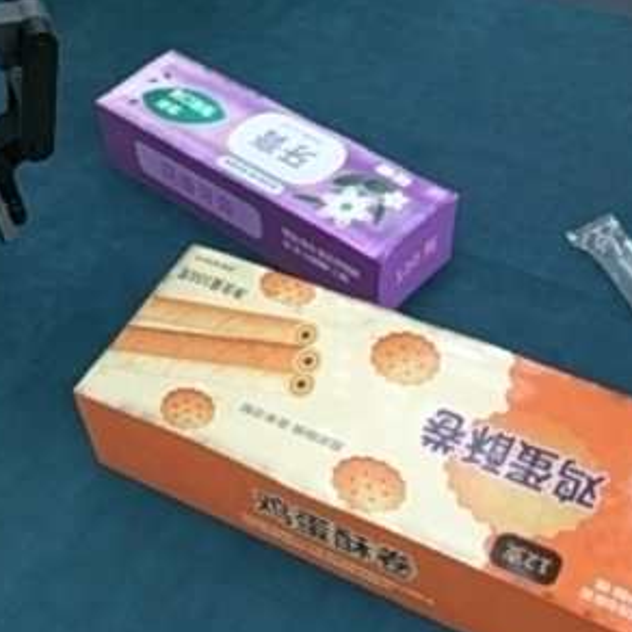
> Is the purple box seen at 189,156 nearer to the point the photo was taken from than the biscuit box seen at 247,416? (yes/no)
no
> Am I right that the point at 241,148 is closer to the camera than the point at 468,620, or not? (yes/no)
no
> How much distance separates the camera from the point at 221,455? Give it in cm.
approximately 34cm
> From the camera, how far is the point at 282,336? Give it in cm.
approximately 38cm
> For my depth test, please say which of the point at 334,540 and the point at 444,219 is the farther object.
the point at 444,219
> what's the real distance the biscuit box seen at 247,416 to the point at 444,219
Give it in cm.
approximately 15cm
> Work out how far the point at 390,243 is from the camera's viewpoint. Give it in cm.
approximately 43cm
